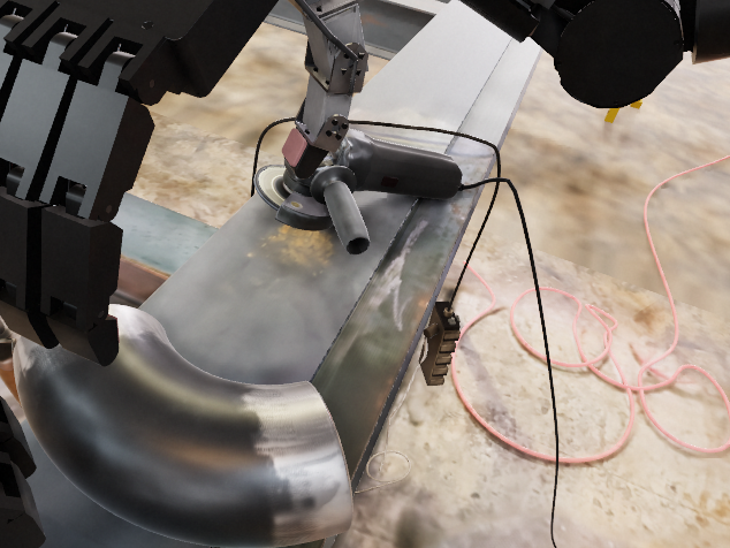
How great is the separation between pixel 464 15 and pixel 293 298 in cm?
105.6

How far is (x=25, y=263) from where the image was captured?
25.2cm

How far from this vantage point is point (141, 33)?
238 mm

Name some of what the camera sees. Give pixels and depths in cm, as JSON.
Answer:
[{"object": "angle grinder", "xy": [306, 204], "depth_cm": 61.7}, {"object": "dark ribbed block", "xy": [446, 337], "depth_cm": 112.0}]

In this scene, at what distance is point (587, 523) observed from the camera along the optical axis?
5.467ft

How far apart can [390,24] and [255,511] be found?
1.382m

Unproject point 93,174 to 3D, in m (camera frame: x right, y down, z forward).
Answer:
(-0.123, -0.045, 0.232)

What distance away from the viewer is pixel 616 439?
6.244ft

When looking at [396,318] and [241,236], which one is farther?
[241,236]

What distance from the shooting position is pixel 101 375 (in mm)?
345

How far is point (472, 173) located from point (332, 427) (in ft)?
1.857

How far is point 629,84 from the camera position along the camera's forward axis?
443 mm

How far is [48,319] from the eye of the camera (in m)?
0.264

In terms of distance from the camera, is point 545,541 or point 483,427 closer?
point 545,541

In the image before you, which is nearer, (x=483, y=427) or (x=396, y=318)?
(x=396, y=318)

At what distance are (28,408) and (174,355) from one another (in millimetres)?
101

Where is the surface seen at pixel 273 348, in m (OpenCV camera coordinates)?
(-0.092, 0.074, 0.512)

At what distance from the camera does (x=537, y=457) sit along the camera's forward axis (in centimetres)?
180.5
